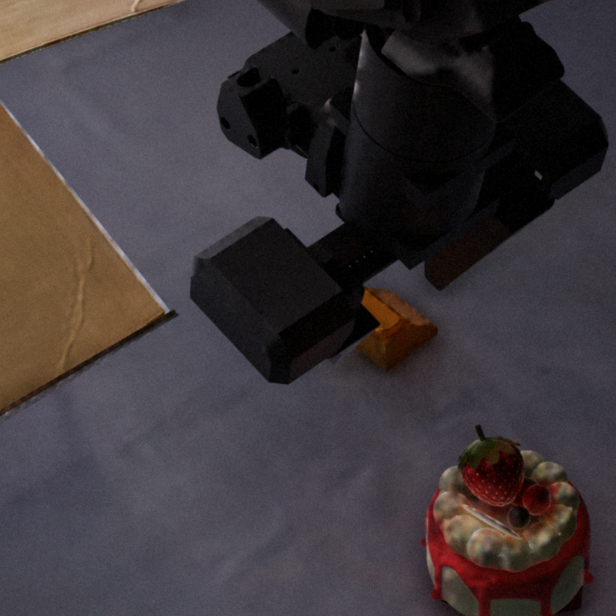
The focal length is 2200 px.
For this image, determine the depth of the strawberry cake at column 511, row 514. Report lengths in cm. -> 84.1 cm.
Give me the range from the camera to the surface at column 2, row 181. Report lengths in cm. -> 84.4 cm.
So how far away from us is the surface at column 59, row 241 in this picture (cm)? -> 83.3 cm.
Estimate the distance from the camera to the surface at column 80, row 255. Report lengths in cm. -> 83.1 cm.
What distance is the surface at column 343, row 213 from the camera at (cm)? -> 89.7 cm.
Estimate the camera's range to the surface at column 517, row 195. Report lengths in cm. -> 94.1 cm.
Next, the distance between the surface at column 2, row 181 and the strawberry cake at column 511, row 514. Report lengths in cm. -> 23.3 cm.
